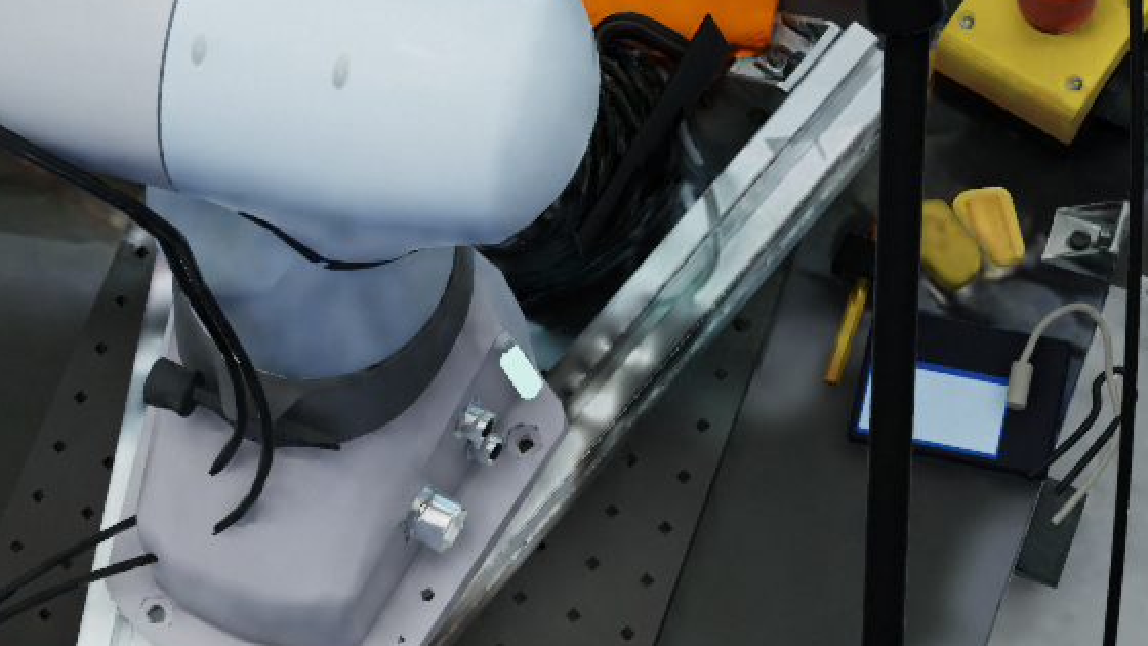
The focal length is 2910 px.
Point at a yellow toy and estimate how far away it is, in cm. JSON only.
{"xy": [999, 240], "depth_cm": 132.5}
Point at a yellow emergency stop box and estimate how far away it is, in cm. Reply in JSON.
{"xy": [1067, 15], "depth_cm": 128.0}
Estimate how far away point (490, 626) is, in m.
1.294
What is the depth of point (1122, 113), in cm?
132.3
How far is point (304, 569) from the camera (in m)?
1.186
